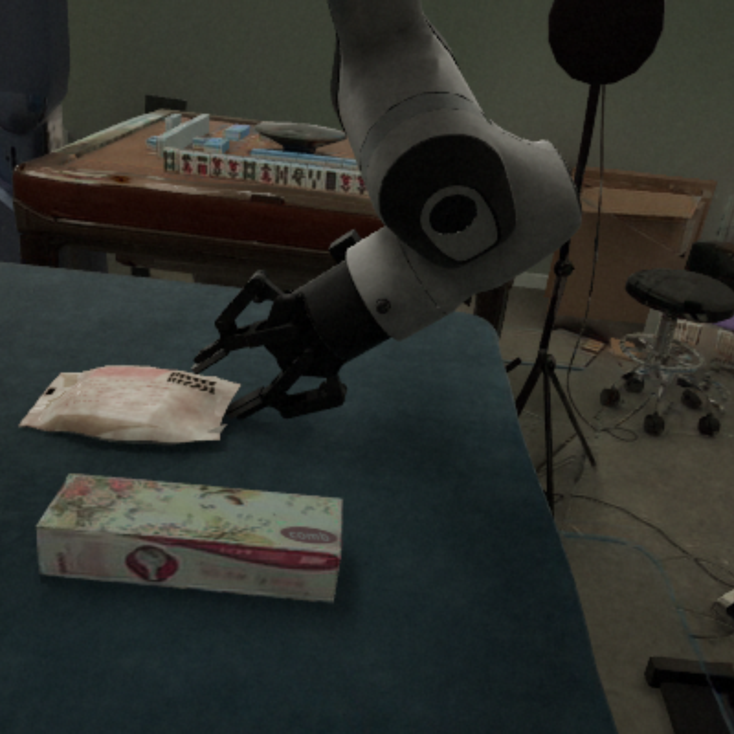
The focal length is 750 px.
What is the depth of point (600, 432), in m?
2.348
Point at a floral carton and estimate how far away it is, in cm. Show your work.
Location: (248, 549)
Opposite edges: (38, 522), (341, 551)
Size in the image = sqrt((341 - 38)^2 + (551 - 522)^2) = 304 px
Physical size ≈ 19.1 cm
Distance = focal length * physical size / size in the image = 750 * 19.1 / 304 = 47.1 cm
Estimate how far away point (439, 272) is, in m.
0.569
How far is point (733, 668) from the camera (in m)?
1.434
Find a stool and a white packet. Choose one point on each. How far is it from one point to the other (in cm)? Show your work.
Stool: at (657, 287), depth ≈ 224.9 cm
White packet: at (68, 404), depth ≈ 63.9 cm
Difference across the image ≈ 117.6 cm
Depth difference = 224.9 - 63.9 = 161.0 cm
Distance = sqrt(difference across the image^2 + depth difference^2) = sqrt(117.6^2 + 161.0^2) = 199.4 cm
